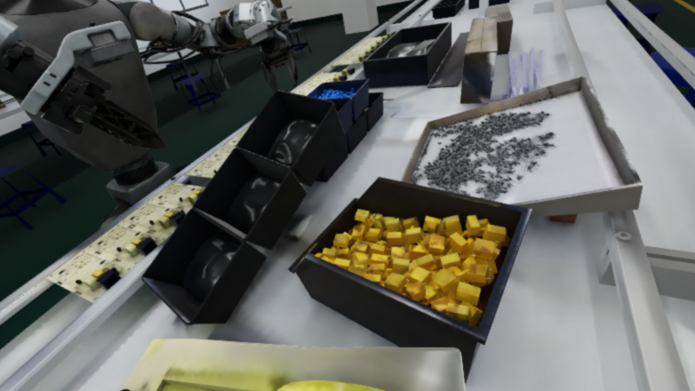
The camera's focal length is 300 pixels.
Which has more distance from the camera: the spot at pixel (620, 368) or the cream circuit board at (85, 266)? The cream circuit board at (85, 266)
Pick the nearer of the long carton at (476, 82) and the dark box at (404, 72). The long carton
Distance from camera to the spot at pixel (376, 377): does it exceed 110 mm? Yes
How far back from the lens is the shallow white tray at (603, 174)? 384 mm
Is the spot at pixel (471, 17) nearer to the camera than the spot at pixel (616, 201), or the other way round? The spot at pixel (616, 201)
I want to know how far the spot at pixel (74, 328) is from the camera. 363 mm
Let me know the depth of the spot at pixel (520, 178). 441 mm
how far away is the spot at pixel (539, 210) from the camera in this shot 371 mm
